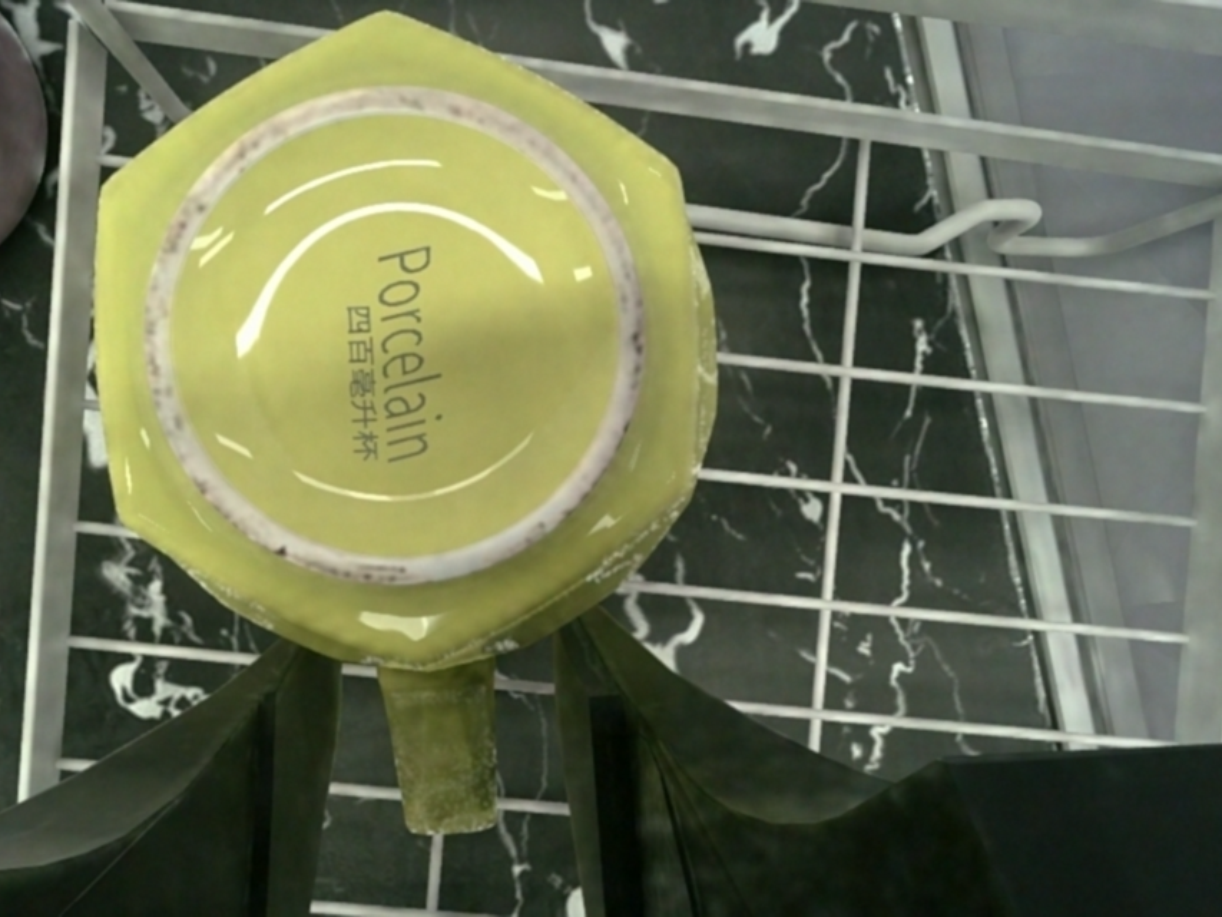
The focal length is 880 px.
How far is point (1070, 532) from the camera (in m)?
0.286
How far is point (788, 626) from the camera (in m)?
0.245
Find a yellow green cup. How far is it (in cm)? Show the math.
Pixel: (384, 234)
Edges: (97, 225), (647, 556)
Size in pixels = √((647 - 97)² + (556 - 225)²) = 642 px
Physical size ≈ 6.5 cm
Depth = focal length × physical size / size in pixels = 880 × 6.5 / 642 = 8.9 cm
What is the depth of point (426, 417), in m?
0.085
